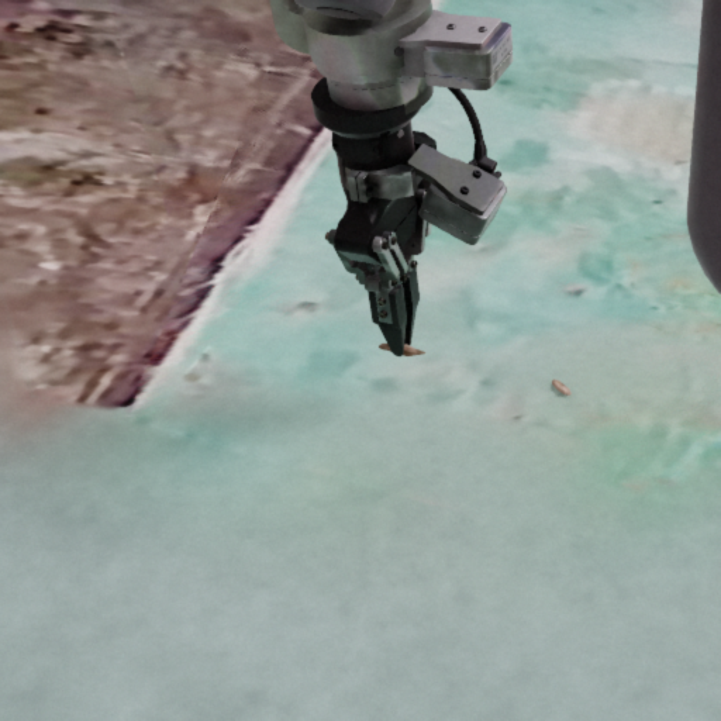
The scene depth at point (368, 16) is 96.8cm.
Point (440, 164) is at a depth of 103.9cm.
The nearer to the camera, of point (716, 251) and point (409, 193), is point (716, 251).
The distance from the camera to point (397, 121) is 100.7cm.
Between point (364, 126) and point (368, 203), the distance is 6.0cm.
The depth of point (368, 203) is 104.7cm.
Along the camera's viewing axis, point (364, 126) is 100.4cm out.
